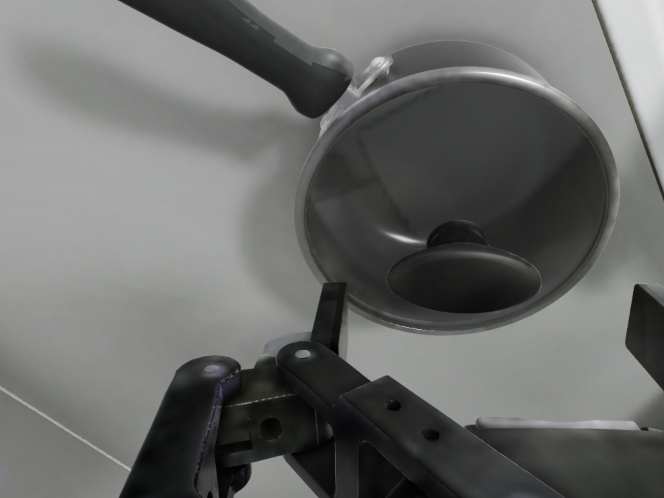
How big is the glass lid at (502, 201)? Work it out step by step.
Actual size: about 15.1 cm
Edges: (294, 201), (618, 201)
Size in the image = 618 - 294 = 324 px
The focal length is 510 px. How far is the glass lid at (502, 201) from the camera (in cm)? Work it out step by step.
Distance = focal length * actual size / size in the image = 510 * 15.1 / 324 = 23.8 cm
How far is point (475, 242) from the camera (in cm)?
21.8
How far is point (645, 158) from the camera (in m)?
0.309
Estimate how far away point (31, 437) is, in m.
0.462
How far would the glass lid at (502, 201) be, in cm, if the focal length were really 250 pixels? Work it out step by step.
Distance = focal length * actual size / size in the image = 250 * 15.1 / 324 = 11.7 cm
